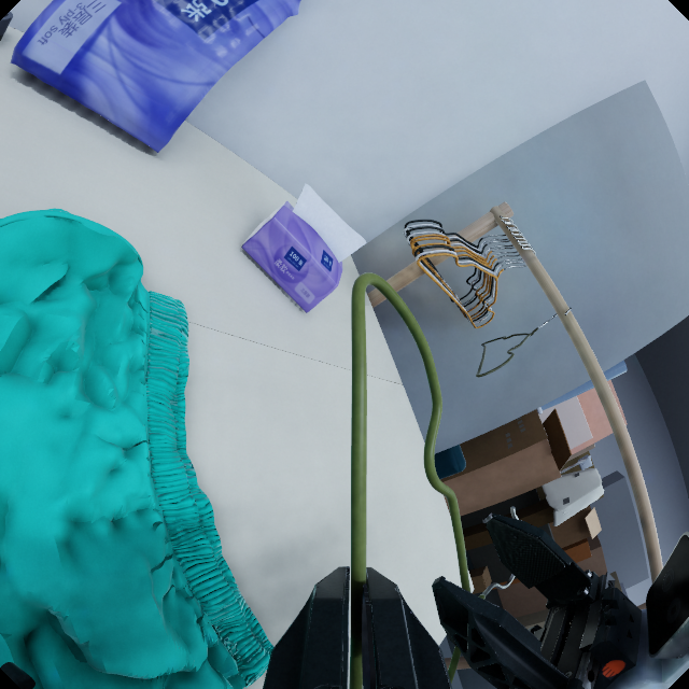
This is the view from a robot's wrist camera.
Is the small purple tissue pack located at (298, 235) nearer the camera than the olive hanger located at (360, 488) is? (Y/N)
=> N
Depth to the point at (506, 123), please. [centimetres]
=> approximately 55.4 centimetres
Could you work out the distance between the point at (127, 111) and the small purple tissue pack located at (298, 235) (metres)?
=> approximately 0.254 metres
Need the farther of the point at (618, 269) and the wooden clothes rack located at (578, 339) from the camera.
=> the point at (618, 269)
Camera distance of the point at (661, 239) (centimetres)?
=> approximately 60.6 centimetres
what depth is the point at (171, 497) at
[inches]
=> approximately 6.2 inches
